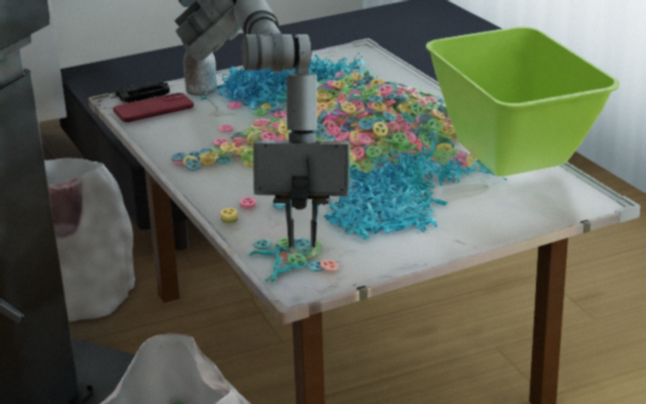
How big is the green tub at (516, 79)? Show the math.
Actual size ≈ 32.8 cm
Edges: (448, 112), (616, 79)
Apparent size = √((616 − 448)² + (112 − 79)²) = 171 px
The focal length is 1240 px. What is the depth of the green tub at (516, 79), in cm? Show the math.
Depth = focal length × actual size / apparent size = 1240 × 32.8 / 171 = 237.8 cm
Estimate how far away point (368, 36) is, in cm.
358.9
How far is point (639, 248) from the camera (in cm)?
300.5
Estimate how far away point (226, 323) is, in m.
2.77
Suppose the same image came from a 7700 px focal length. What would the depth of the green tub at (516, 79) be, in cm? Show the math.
Depth = focal length × actual size / apparent size = 7700 × 32.8 / 171 = 1477.0 cm
